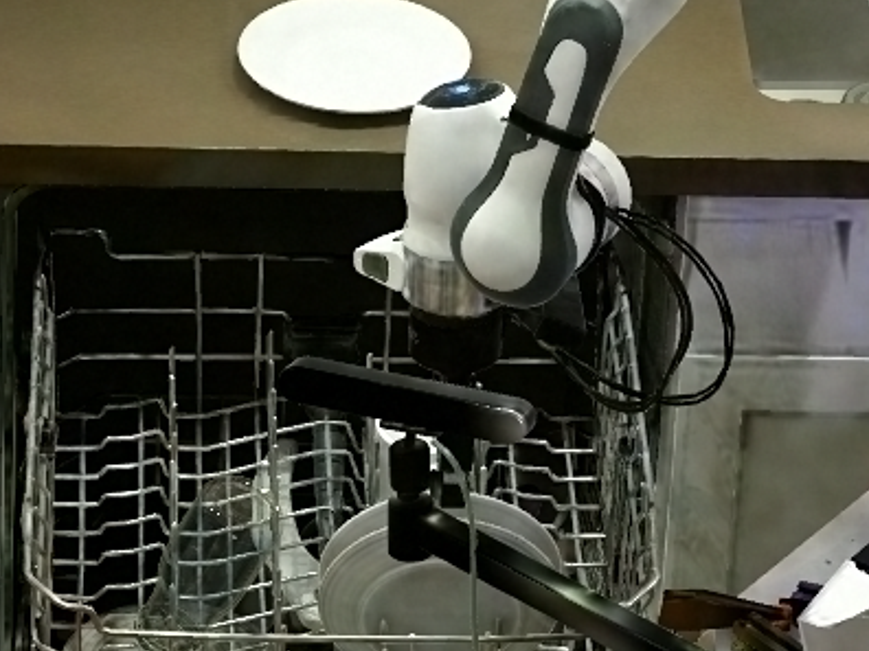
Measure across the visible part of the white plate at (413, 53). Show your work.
True size ≈ 20.2 cm
Opposite edges: (239, 53), (471, 53)
Apparent size = 471 - 239 = 232 px
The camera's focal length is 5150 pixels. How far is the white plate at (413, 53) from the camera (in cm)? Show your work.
Distance = focal length · true size / apparent size = 5150 · 20.2 / 232 = 448.4 cm
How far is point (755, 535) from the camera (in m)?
4.65
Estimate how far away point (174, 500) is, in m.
4.36
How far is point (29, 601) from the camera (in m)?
4.75
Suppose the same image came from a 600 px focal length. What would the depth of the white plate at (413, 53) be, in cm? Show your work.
Distance = focal length · true size / apparent size = 600 · 20.2 / 232 = 52.2 cm
